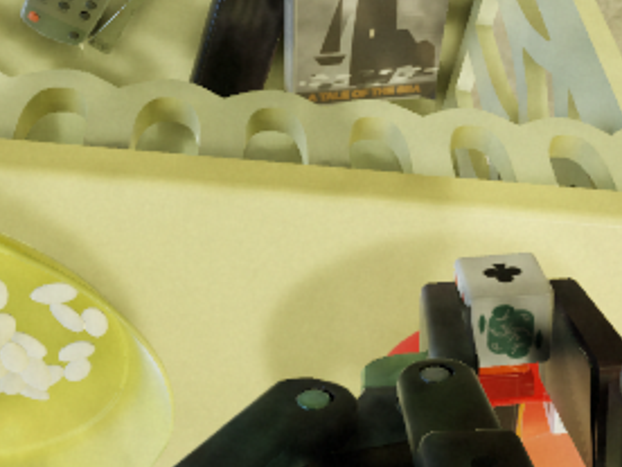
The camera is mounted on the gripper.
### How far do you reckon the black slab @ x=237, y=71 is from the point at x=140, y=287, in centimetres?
35.1 cm.

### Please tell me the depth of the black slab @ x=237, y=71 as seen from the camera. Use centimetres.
61.2 cm.

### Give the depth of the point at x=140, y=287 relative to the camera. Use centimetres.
28.9 cm.

